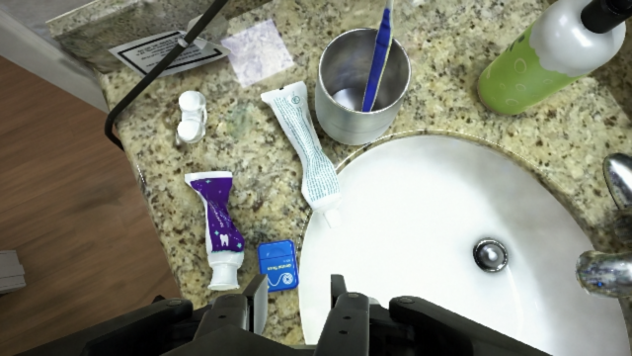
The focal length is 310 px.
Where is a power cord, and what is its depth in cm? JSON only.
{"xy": [155, 73], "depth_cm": 32.4}
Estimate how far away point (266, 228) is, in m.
0.349
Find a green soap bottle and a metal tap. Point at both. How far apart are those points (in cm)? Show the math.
Green soap bottle: pixel (557, 30), depth ~ 25.1 cm
Metal tap: pixel (611, 273), depth ~ 26.6 cm
Gap across the image ~ 20.9 cm
Depth gap = 26.6 - 25.1 = 1.5 cm
Total distance = sqrt(gap across the image**2 + depth gap**2) = sqrt(20.9**2 + 1.5**2) = 21.0 cm
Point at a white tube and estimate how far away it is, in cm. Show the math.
Position in the image: (321, 173)
Opposite edges: (282, 88), (324, 211)
Size in the image = sqrt((324 - 282)**2 + (211 - 88)**2) = 130 px
Physical size ~ 14.7 cm
Depth = focal length * physical size / size in the image = 310 * 14.7 / 130 = 35.1 cm
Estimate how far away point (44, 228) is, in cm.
118.6
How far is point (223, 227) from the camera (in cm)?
32.7
